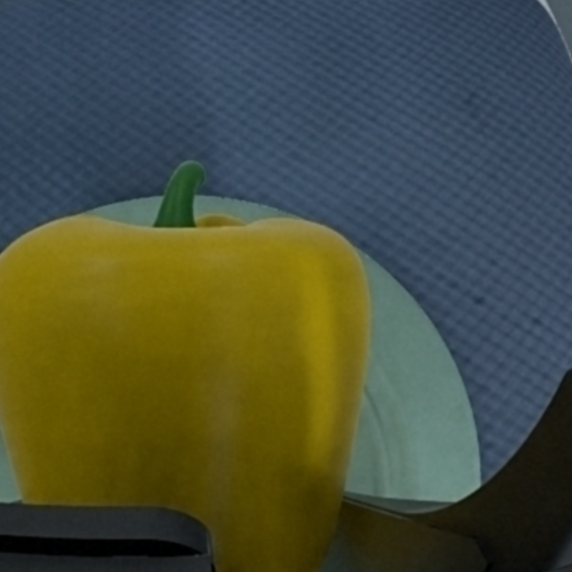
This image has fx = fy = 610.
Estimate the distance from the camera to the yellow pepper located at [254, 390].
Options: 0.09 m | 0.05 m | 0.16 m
0.09 m
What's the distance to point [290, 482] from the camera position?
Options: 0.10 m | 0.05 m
0.10 m
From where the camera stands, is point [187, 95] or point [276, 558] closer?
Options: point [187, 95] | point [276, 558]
point [276, 558]
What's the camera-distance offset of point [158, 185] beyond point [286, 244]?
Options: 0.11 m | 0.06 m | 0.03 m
0.11 m
